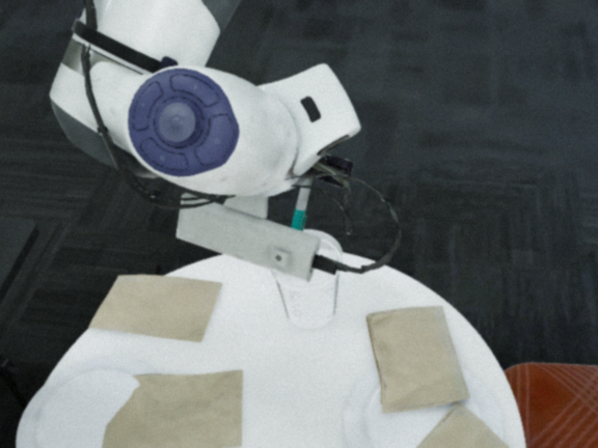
The depth offset of point column 39, row 239 relative to the brown napkin near column 409, row 365 is 1.24 meters.
Point column 485, row 132 lies at roughly 2.34 meters from the camera.
The brown napkin near column 409, row 365 and point column 371, row 221 sit about 1.22 meters from each other.
Looking through the camera, point column 581, row 167 is about 2.19 meters away.
From the viewpoint of this photo, point column 588, row 270 is 1.90 meters away.
Point column 39, row 239 lies at a distance from point column 485, row 132 of about 1.45 meters.
